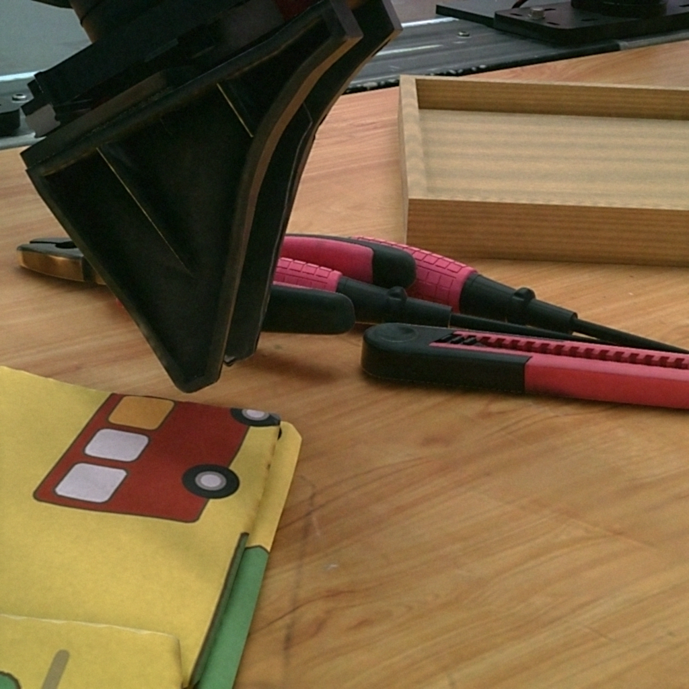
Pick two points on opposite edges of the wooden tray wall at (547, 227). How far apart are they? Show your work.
True size: about 2.6 cm
Opposite edges: (546, 261), (549, 198)
Size in the image = sqrt((549 - 546)^2 + (261 - 198)^2) = 63 px
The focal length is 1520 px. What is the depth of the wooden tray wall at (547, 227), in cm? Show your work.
Distance = focal length * true size / size in the image = 1520 * 2.6 / 63 = 62.7 cm
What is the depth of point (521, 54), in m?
1.02
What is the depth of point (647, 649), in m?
0.37
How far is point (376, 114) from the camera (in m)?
0.86
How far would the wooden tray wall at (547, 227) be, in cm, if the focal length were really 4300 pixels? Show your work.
Distance = focal length * true size / size in the image = 4300 * 2.6 / 63 = 177.5 cm
